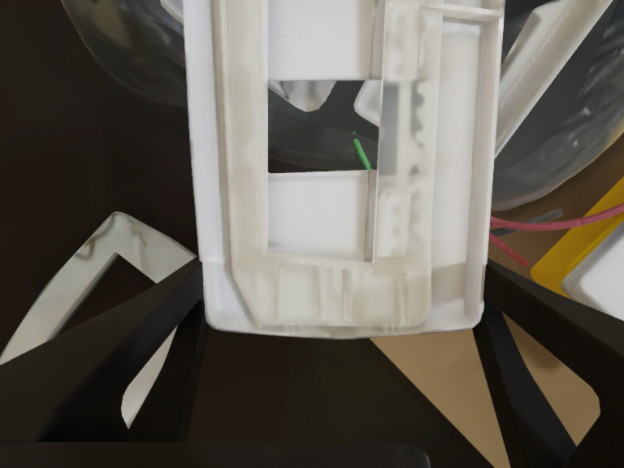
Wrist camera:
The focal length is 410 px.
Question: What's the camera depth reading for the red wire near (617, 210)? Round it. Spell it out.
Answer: fifteen centimetres

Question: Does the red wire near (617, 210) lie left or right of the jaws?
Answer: right

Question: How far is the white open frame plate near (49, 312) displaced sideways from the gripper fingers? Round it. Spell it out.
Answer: fifteen centimetres to the left

